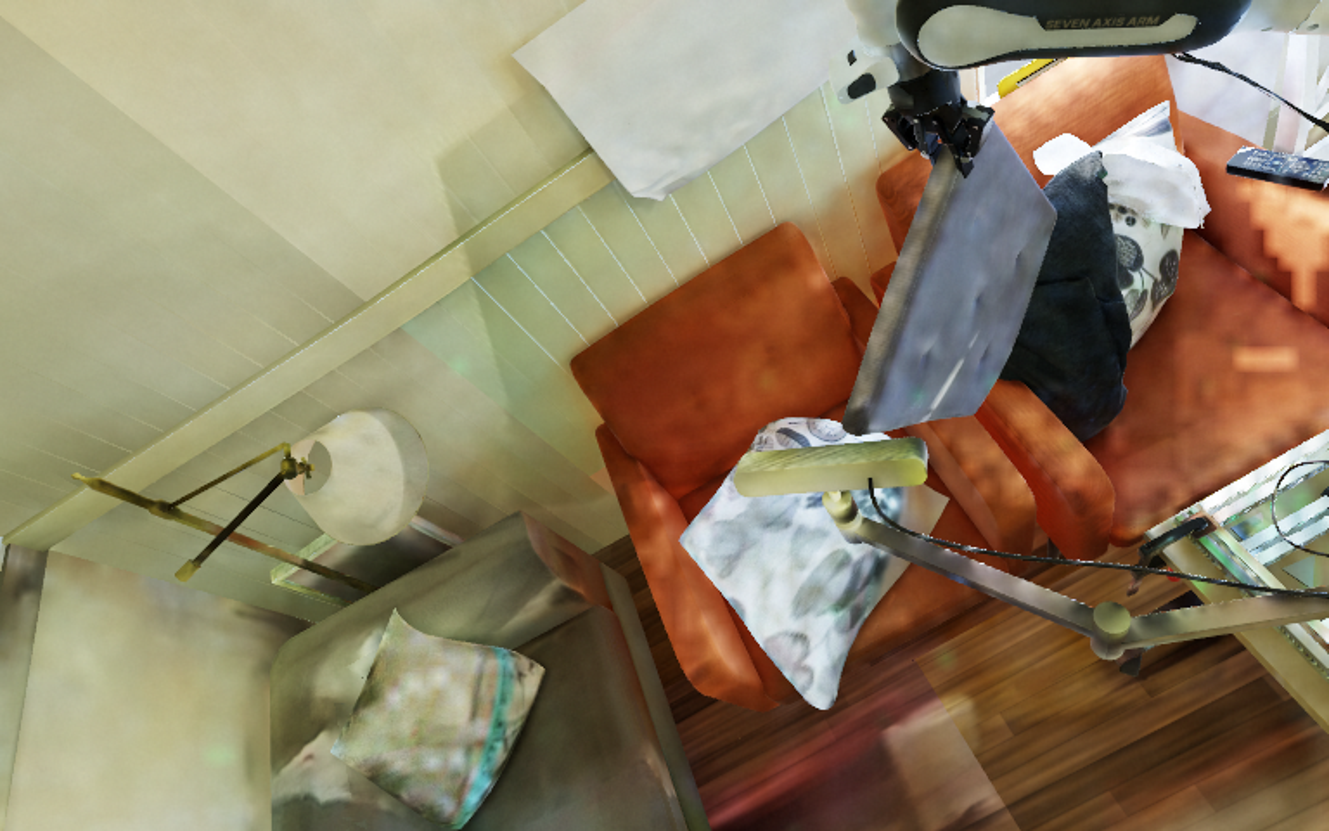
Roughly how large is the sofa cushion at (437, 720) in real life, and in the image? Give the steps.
Actual size ≈ 36.7 cm
Edge pixels: (362, 687), (510, 753)
Size in the image = √((510 − 362)² + (753 − 687)²) = 162 px
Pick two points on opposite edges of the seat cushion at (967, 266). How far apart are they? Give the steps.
Actual size ≈ 39.2 cm
Edge pixels: (913, 424), (1010, 145)
Size in the image = √((1010 − 913)² + (424 − 145)²) = 295 px
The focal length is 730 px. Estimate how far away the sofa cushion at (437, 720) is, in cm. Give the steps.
Distance from the camera = focal length × actual size ÷ size in the image = 730 × 36.7 ÷ 162 = 165.4 cm
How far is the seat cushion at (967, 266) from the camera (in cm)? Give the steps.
Distance from the camera = focal length × actual size ÷ size in the image = 730 × 39.2 ÷ 295 = 97.0 cm
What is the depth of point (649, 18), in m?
1.133
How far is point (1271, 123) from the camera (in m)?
1.972
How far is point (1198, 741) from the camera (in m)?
1.568
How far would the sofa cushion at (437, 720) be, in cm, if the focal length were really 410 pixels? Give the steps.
Distance from the camera = focal length × actual size ÷ size in the image = 410 × 36.7 ÷ 162 = 92.9 cm
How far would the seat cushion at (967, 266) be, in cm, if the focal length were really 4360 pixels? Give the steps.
Distance from the camera = focal length × actual size ÷ size in the image = 4360 × 39.2 ÷ 295 = 579.4 cm
